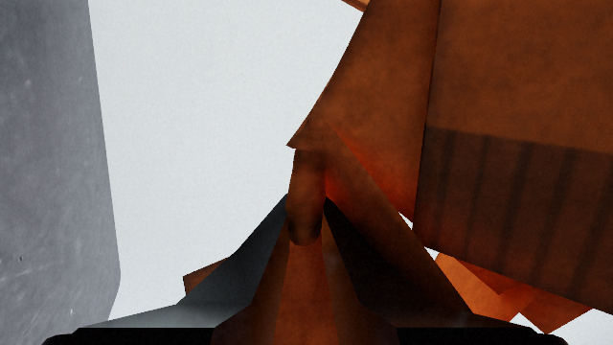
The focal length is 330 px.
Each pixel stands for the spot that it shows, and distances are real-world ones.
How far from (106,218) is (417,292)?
2.379 ft

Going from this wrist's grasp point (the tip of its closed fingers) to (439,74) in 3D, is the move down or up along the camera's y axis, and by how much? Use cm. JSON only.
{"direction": "up", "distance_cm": 3.4}

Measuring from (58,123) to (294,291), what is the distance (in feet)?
1.435

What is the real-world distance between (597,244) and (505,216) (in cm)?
1.5

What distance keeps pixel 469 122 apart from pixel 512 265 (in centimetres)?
3.3

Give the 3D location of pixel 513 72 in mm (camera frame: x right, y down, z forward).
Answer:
(39, -19, 63)

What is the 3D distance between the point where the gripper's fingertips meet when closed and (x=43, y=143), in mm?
413

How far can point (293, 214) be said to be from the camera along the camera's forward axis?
109 mm

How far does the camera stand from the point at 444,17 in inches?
2.64

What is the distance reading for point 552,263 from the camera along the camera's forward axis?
0.068 m

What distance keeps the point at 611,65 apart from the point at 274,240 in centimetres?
8.1

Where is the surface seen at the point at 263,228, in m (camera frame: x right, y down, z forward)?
(-0.013, 0.017, 0.102)

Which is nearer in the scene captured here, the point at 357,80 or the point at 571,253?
the point at 571,253

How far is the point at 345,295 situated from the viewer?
0.088 meters

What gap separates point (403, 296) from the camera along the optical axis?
7.6cm

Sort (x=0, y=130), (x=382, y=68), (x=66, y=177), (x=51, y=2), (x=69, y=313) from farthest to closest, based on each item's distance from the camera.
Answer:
(x=69, y=313) → (x=66, y=177) → (x=51, y=2) → (x=0, y=130) → (x=382, y=68)

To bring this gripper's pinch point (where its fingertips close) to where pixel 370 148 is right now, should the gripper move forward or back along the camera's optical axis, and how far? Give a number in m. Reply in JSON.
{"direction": "back", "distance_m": 0.038}

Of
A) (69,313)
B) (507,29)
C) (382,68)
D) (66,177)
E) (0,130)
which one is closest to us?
(507,29)

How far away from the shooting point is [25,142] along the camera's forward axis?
35.7 cm

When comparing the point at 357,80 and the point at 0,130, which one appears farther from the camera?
the point at 0,130

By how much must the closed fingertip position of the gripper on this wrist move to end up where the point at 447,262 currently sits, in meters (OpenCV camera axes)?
(0.059, 0.024, 0.009)

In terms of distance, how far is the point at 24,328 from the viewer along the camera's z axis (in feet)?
1.239

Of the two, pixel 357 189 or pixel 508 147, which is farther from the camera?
pixel 357 189

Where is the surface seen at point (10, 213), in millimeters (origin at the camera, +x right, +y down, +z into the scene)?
(-299, 41, 337)

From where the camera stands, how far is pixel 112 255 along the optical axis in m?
0.720

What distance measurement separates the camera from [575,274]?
6.6 cm
